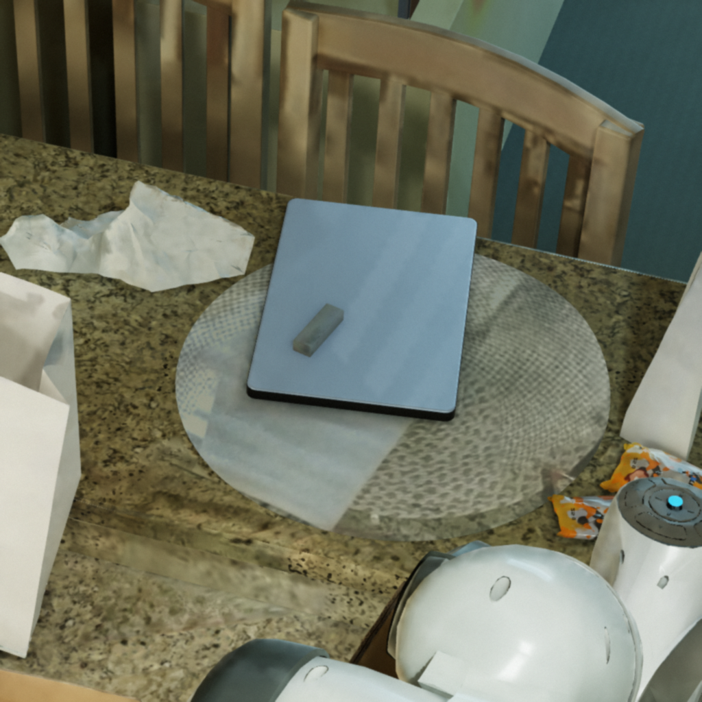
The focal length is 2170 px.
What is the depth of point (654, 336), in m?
2.167
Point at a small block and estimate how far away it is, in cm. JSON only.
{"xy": [306, 337], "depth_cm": 209.4}
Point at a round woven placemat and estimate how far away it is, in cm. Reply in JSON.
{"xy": [502, 417], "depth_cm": 206.4}
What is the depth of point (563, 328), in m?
2.165
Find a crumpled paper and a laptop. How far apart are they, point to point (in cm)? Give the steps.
Crumpled paper: at (153, 254), depth ~ 212.3 cm
Laptop: at (410, 307), depth ~ 215.5 cm
Difference across the image ~ 25.8 cm
Depth difference = 215.5 - 212.3 = 3.2 cm
Straight-line distance = sqrt(difference across the image**2 + depth difference**2) = sqrt(25.8**2 + 3.2**2) = 26.0 cm
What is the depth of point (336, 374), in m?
2.078
